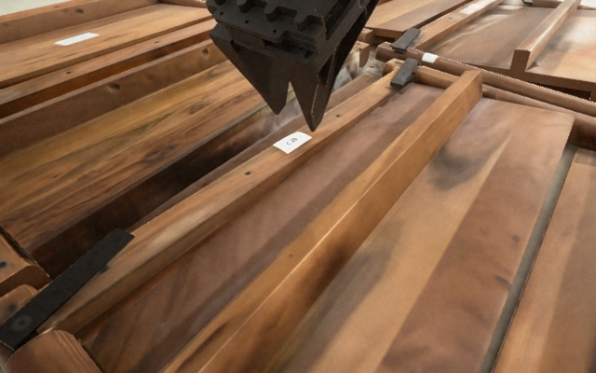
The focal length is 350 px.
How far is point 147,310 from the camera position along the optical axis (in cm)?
25.5

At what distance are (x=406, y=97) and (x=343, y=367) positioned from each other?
0.40 metres

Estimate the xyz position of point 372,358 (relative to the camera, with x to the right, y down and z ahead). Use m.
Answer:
(0.046, 0.108, 0.216)

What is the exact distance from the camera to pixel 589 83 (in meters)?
0.51

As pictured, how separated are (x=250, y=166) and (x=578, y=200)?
0.36m

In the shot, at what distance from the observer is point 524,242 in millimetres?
280

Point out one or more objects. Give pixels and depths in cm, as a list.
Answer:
- white code label [297,139]: 39.3 cm

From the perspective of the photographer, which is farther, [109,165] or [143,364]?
[109,165]

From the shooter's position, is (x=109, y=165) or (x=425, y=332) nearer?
(x=425, y=332)

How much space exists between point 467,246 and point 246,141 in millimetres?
268

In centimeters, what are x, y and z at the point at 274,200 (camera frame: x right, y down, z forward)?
(-2.4, 1.3, 34.4)

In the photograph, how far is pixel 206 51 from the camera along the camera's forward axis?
53.7 centimetres

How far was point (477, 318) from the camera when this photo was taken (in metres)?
0.23

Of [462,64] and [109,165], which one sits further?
[462,64]

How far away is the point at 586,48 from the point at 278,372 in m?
0.75

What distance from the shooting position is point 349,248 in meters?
0.28

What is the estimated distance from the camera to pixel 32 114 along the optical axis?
0.38m

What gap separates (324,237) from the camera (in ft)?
0.82
